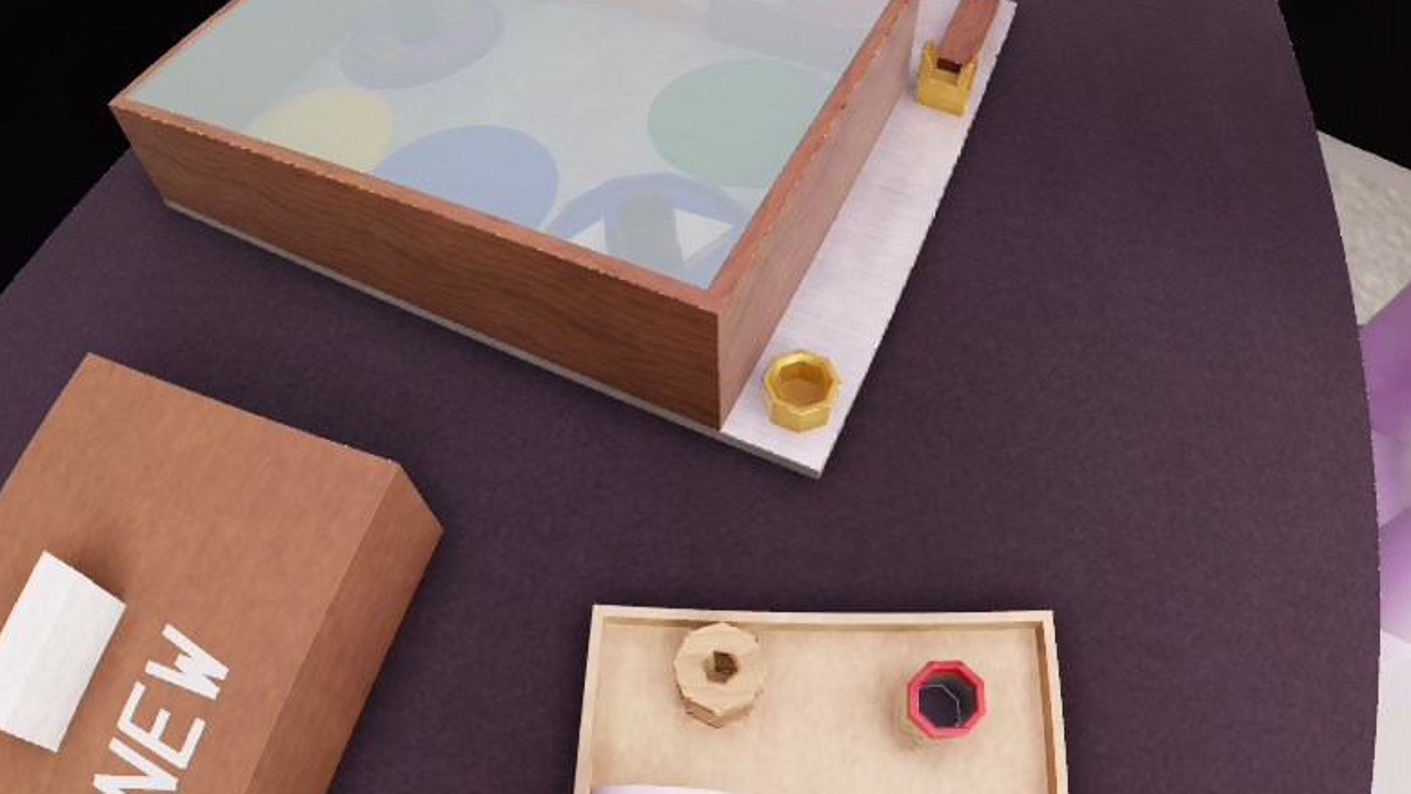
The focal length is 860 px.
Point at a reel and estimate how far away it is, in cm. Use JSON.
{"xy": [740, 696], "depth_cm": 19.0}
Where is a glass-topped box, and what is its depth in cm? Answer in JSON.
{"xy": [732, 169], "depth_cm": 24.0}
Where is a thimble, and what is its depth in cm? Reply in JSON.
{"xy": [934, 716], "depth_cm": 20.0}
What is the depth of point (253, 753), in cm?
16.8
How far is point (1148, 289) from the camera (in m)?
0.290
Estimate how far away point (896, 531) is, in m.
0.241
